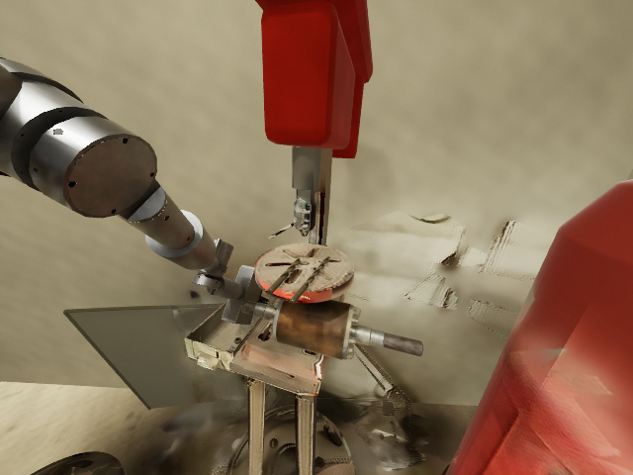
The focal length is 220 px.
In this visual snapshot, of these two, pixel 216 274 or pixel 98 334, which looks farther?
pixel 98 334

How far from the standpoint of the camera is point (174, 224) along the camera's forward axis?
204mm

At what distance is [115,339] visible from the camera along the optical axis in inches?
40.93

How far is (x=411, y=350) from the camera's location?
1.316 ft

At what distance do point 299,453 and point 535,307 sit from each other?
656mm

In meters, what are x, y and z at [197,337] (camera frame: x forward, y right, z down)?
(0.551, -0.300, 0.253)

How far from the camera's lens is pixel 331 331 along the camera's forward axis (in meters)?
0.40

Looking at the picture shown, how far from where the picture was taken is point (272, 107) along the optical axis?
32.1 cm

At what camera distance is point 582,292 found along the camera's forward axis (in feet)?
0.94

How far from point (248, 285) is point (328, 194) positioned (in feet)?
1.04

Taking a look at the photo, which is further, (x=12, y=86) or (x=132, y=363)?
(x=132, y=363)

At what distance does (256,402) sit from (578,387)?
1.999ft

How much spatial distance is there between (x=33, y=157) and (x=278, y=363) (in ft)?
1.52

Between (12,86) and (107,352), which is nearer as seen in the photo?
(12,86)

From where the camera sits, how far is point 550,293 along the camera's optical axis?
13.21 inches

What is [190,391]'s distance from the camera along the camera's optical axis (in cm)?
125.9

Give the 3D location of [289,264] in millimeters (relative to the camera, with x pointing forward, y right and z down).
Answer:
(450, -56, 56)
